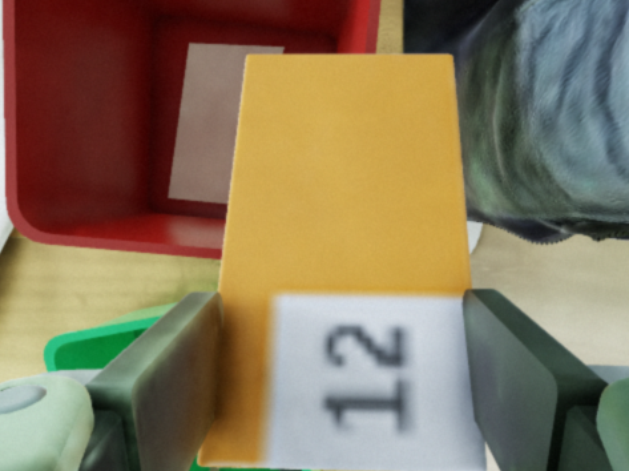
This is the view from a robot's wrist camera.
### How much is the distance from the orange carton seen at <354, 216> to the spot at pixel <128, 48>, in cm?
19.4

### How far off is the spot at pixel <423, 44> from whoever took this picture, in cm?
44.3

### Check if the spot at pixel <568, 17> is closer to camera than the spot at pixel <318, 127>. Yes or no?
No.

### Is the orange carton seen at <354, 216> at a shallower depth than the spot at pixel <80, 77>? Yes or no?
Yes.

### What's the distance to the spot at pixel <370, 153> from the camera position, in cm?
9.8

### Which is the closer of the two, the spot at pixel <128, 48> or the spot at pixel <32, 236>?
spot at pixel <32, 236>

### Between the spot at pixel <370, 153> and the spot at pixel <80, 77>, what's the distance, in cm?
15.7

